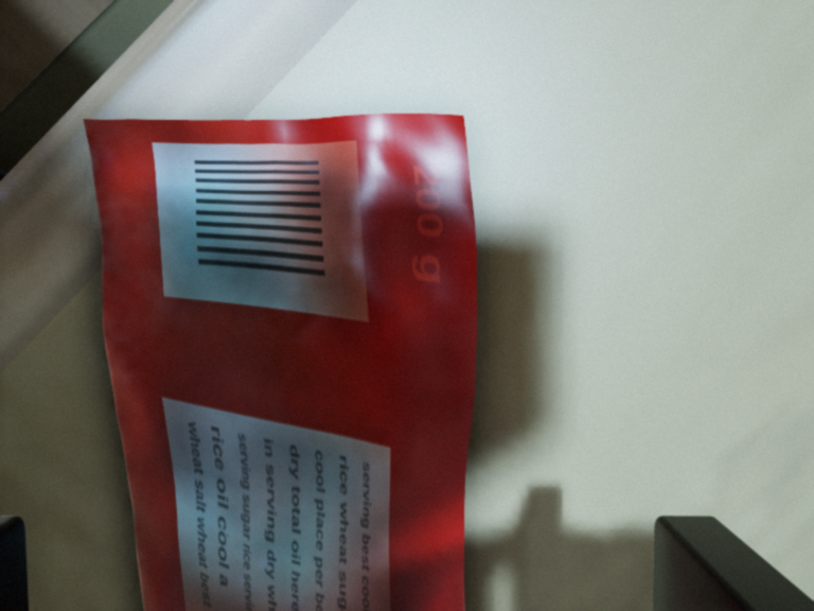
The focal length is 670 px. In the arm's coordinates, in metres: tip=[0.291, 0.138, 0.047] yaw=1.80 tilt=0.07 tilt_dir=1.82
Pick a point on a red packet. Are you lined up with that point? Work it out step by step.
Red packet: pixel (341, 423)
Going straight down, the gripper lands at: (349, 511)
Gap right in the image: about 0.000 m
Gap up in the image: about 0.016 m
Image right, in the arm's axes = (cos(yaw), sin(yaw)) = (cos(1.80), sin(1.80)) = (-0.227, 0.974)
Image up, in the arm's axes = (-sin(yaw), cos(yaw)) = (-0.974, -0.227)
Move = gap right * image right + gap up * image up = 0.000 * (-0.227, 0.974) + 0.016 * (-0.974, -0.227) = (-0.016, -0.004) m
New position = tip + move = (0.291, 0.138) + (-0.016, -0.004) = (0.275, 0.134) m
Length of the move = sqrt((-0.016)^2 + (-0.004)^2) = 0.016 m
Lined up (within 0.02 m)? 0.016 < 0.02, so yes
